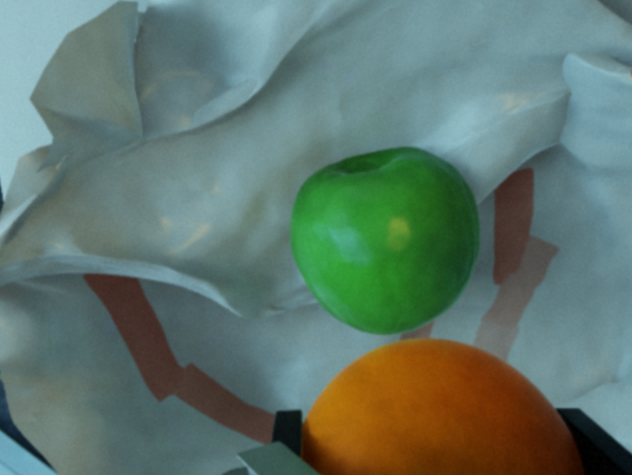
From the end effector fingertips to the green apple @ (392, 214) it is 8.0cm.
